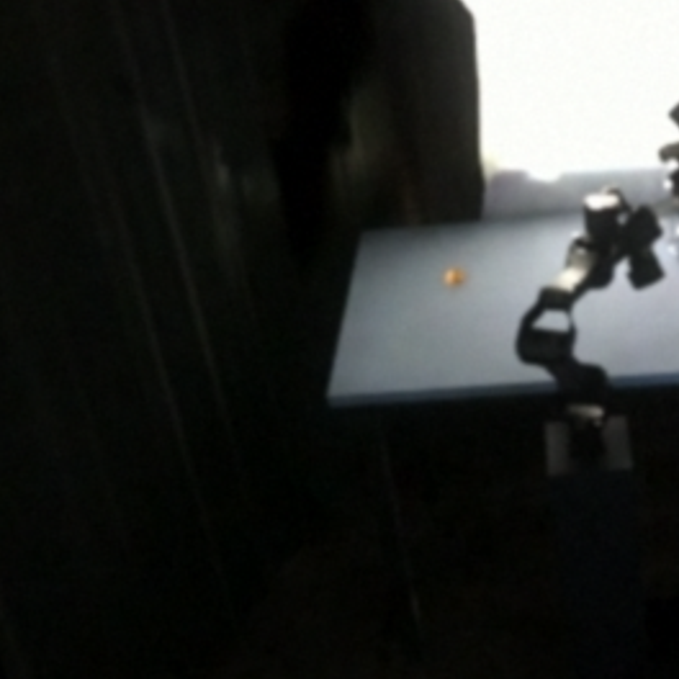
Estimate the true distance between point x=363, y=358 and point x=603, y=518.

Just about 1.9 ft.

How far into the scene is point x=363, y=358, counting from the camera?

9.2 ft or so.

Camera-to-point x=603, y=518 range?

It's about 8.2 ft away.

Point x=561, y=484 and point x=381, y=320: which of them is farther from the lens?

Point x=381, y=320 is deeper.

